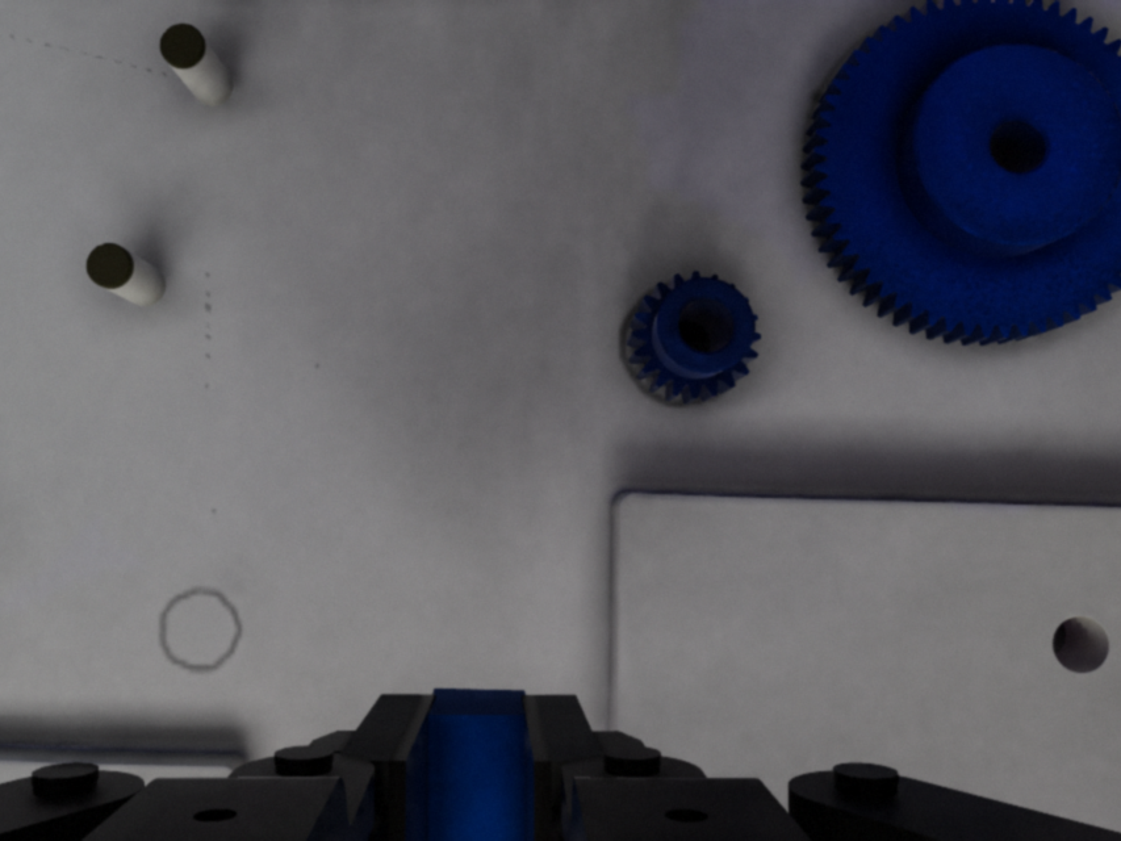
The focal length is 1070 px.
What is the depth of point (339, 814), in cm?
7.0
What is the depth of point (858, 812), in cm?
7.9
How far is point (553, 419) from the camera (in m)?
0.193
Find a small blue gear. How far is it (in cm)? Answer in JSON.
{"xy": [682, 364], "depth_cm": 17.4}
